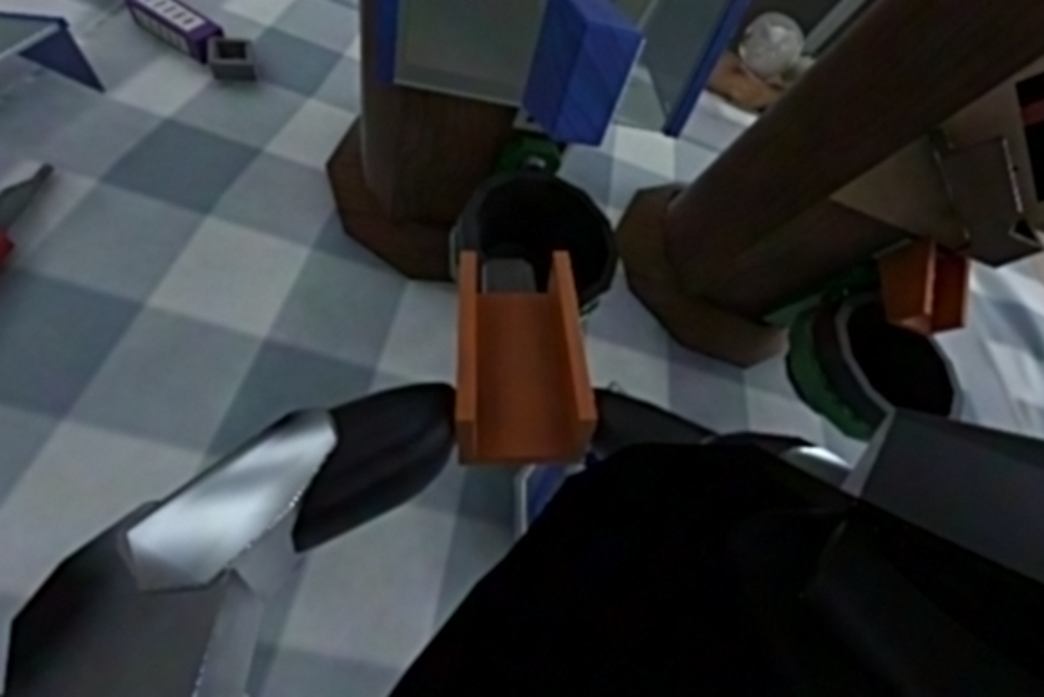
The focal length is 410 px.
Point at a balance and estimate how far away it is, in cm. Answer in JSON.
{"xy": [149, 4], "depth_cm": 24.7}
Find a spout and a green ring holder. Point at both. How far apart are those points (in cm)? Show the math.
Spout: at (541, 417), depth ≈ 7.3 cm
Green ring holder: at (525, 147), depth ≈ 16.9 cm
Difference in the image plane ≈ 8.3 cm
Depth difference = 16.9 - 7.3 = 9.6 cm
Total distance = √(difference in the image plane² + depth difference²) = √(8.3² + 9.6²) = 12.7 cm
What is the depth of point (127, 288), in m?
0.189
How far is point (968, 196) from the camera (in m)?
0.142
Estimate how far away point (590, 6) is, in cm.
8.1
